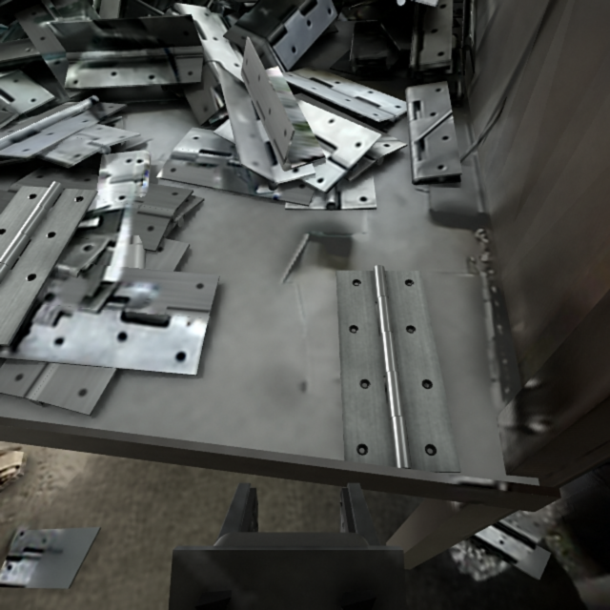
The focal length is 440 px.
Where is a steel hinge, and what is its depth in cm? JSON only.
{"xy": [157, 63], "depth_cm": 39.9}
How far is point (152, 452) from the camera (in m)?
0.21
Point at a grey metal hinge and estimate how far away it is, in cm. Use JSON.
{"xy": [397, 440], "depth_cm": 21.6}
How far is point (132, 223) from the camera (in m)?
0.30
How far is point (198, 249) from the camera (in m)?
0.30
